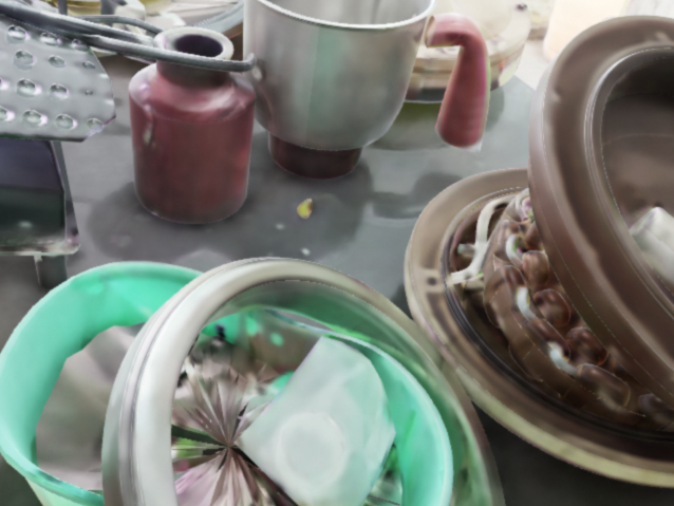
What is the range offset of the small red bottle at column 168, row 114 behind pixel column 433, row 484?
0.127 m
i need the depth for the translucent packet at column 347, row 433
0.227 m
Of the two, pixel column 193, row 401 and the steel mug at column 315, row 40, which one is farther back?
The steel mug at column 315, row 40
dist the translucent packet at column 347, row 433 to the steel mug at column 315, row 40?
0.215 m
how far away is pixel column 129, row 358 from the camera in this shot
0.203 m
